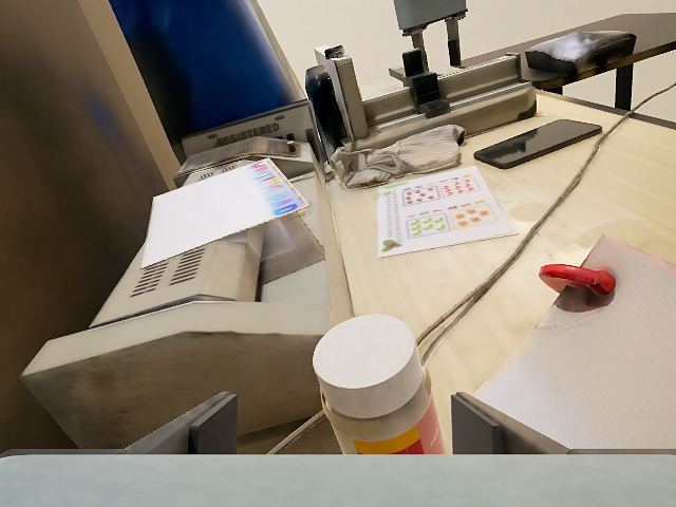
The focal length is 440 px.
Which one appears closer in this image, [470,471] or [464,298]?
[470,471]

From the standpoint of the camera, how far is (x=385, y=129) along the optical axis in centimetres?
75.2

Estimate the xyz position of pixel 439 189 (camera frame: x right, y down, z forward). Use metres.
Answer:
(0.142, -0.089, 0.607)

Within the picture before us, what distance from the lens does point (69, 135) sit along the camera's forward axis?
82.3cm

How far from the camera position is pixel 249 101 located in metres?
0.75

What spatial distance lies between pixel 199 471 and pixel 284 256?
353 millimetres

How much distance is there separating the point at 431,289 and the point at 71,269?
57.8 cm

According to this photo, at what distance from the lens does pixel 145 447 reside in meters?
0.11

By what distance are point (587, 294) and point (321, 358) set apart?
165mm

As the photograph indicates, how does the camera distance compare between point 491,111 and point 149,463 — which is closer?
point 149,463

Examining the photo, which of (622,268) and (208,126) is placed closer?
(622,268)

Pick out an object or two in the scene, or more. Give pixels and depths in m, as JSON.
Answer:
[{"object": "pale grey package", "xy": [568, 48], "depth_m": 0.903}, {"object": "black phone", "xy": [505, 149], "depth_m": 0.651}, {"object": "white writing pad sheet", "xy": [258, 196], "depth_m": 0.440}, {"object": "white workbook sheet", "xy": [470, 203], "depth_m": 0.547}, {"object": "long thin cord", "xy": [434, 326], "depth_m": 0.353}, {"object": "grey striped cloth rag", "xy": [352, 172], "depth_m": 0.719}]

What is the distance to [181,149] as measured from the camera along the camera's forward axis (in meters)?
0.76

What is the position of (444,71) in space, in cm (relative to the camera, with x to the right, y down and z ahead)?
(26.6, -45.6, 109.0)

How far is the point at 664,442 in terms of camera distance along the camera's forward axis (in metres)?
0.20

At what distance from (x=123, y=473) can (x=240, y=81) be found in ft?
2.47

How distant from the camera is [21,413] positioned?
498 mm

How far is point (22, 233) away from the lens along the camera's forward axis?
601 mm
